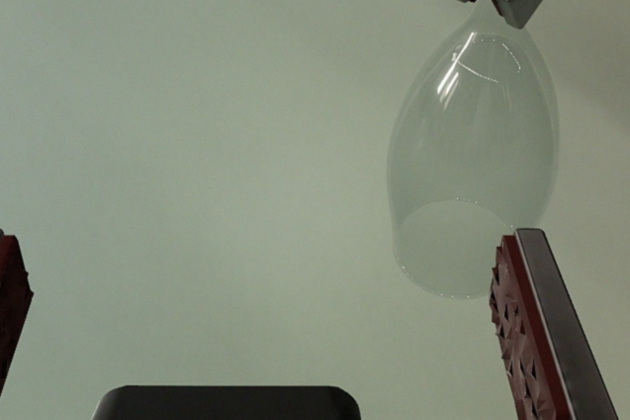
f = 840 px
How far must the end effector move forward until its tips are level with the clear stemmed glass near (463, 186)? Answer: 0.089 m.
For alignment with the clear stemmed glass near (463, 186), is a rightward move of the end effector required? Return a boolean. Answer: True
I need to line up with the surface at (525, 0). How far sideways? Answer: Right: 0.067 m.
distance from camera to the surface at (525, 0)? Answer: 0.218 m.
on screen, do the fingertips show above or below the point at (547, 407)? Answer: Above.
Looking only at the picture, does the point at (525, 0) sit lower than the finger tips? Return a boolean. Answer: False.
